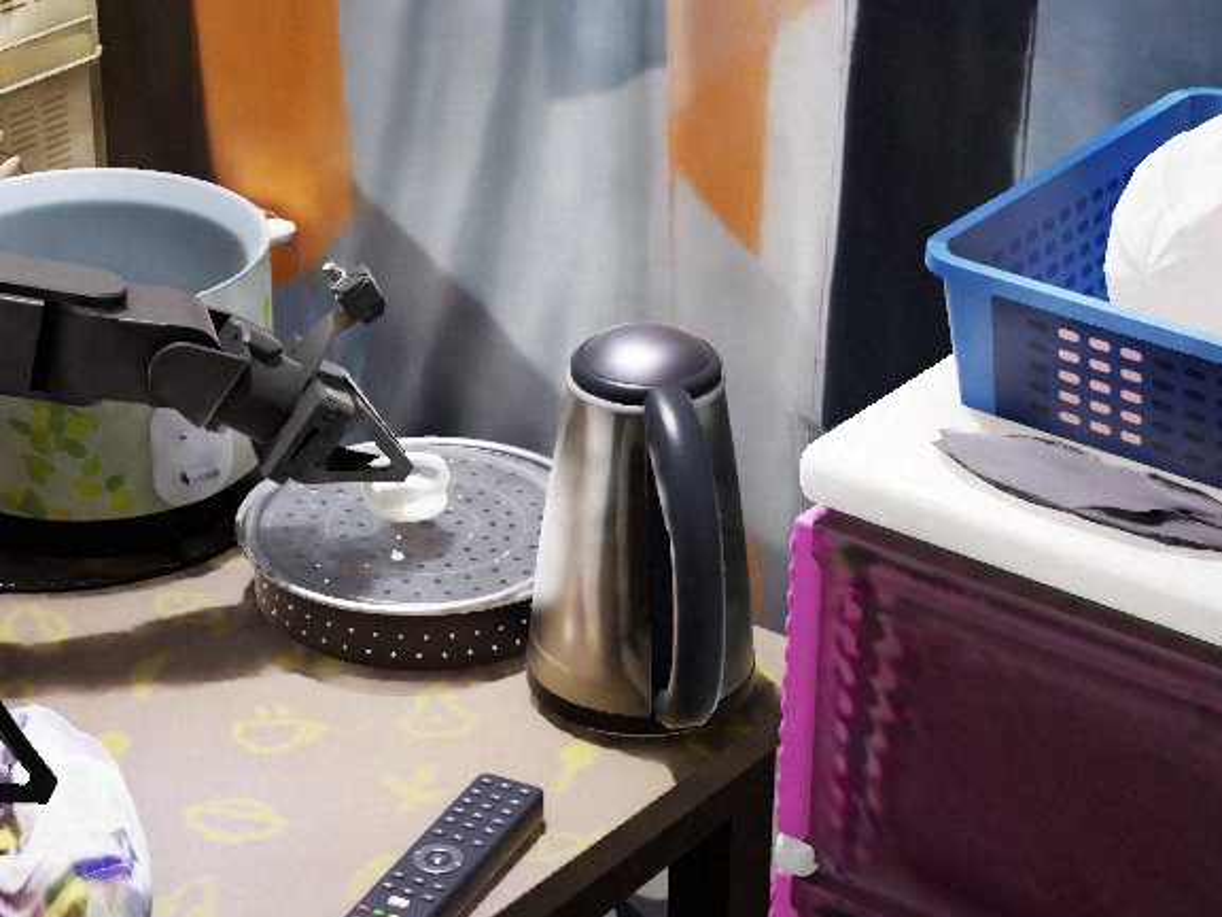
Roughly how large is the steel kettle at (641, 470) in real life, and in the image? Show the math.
Real span ≈ 24.4 cm
Edge pixels: (641, 322), (641, 715)
Span in pixels = 715 - 322 = 393 px
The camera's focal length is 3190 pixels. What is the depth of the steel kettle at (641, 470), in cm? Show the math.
Depth = focal length · real span / span in pixels = 3190 · 24.4 / 393 = 198.1 cm
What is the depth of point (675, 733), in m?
1.992
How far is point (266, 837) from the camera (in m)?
1.889
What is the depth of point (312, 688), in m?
2.036
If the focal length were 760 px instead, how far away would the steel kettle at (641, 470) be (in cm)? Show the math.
Depth = focal length · real span / span in pixels = 760 · 24.4 / 393 = 47.2 cm
